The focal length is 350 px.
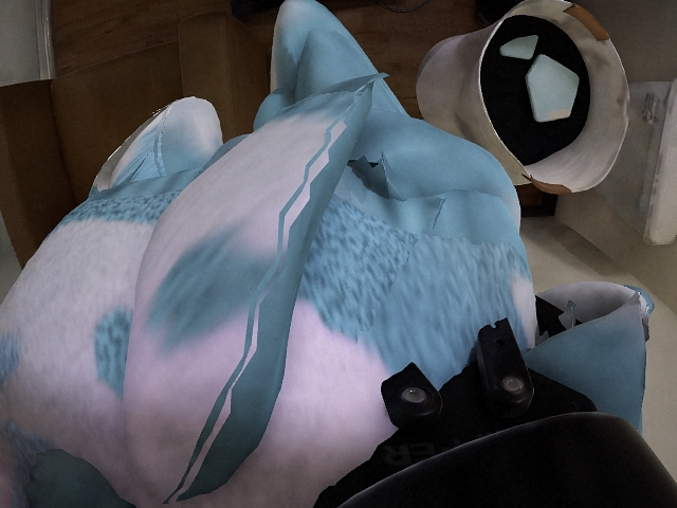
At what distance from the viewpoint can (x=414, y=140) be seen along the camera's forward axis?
10.6cm

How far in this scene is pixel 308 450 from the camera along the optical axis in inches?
2.37

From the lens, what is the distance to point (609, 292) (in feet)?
0.341

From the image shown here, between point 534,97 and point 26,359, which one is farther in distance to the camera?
point 534,97

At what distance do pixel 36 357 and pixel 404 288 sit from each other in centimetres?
9.3

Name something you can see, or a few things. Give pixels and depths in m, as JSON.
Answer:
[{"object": "white basket", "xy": [445, 77], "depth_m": 0.726}, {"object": "pale blue pentagon", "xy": [559, 80], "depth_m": 0.644}]

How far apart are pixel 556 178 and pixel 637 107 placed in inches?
18.12

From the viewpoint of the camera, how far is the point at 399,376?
0.258ft

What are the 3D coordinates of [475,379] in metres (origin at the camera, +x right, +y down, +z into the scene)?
(0.037, 0.034, 0.085)

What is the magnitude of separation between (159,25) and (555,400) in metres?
1.541

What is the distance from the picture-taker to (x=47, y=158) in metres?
0.759

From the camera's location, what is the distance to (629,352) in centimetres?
7.2

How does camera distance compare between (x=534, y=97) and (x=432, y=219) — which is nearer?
(x=432, y=219)

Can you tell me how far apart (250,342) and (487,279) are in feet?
0.257

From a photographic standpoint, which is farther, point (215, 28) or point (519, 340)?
point (215, 28)

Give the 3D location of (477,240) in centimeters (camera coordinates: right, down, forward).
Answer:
(4.4, -0.4, 10.4)

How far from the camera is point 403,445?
2.61 inches

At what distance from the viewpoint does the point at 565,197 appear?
1342 mm
